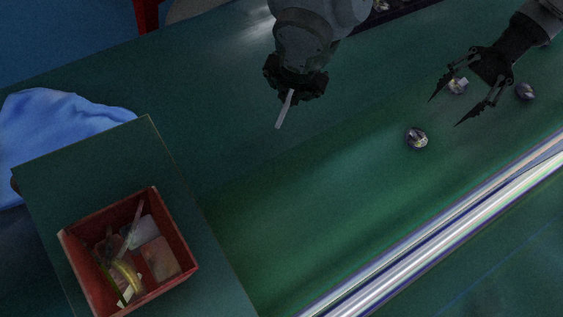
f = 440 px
Prompt: Does pixel 29,112 appear deeper in the image than the flat rounded rectangle at pixel 158,255?
[A] Yes
[B] No
Response: A

Prompt: From the camera, how far is the thin rod at pixel 119,256?
[A] 76 in
[B] 38 in
[C] 19 in
[D] 151 in
Response: C

Prompt: So how far is pixel 320,17 from the thin rod at pixel 119,256?
[A] 29 in
[B] 6 in
[C] 13 in
Response: C

Prompt: Tell me if pixel 290,16 is nearer to the camera than 24 in.
[A] No
[B] Yes
Response: B

Prompt: How far into the scene is pixel 53,103, counting from the camera?
[A] 56 in
[B] 27 in
Response: B

Prompt: How far back from the lens is pixel 144,285?
[A] 20 in
[B] 12 in
Response: A

Prompt: Depth comparison between pixel 320,17 and pixel 22,109: which is farther?
[A] pixel 320,17
[B] pixel 22,109
Response: B

